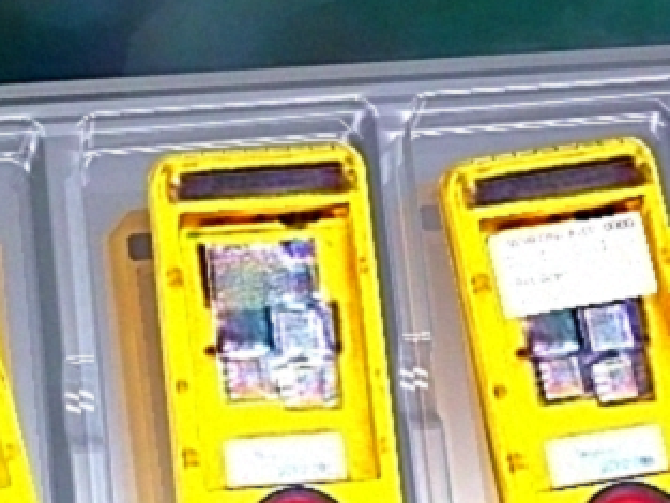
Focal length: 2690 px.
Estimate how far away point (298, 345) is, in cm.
75.9
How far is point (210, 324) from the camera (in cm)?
76.0
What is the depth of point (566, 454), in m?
0.757
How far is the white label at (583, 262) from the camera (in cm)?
78.6
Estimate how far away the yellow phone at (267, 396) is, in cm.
74.5
